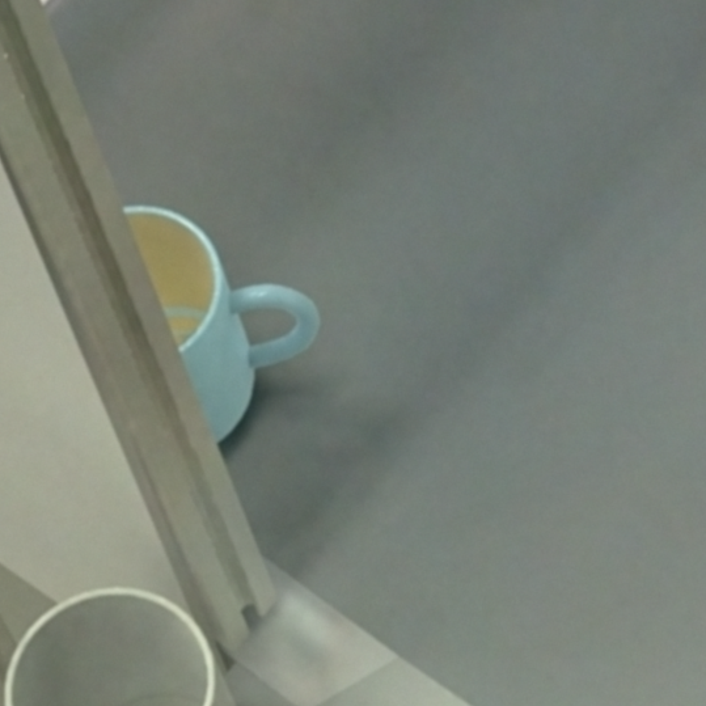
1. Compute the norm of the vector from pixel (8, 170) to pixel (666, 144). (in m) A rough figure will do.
0.5
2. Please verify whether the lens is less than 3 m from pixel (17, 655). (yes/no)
yes
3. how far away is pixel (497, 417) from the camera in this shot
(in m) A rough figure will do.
1.6
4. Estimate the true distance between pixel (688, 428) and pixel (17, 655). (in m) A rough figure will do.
0.3
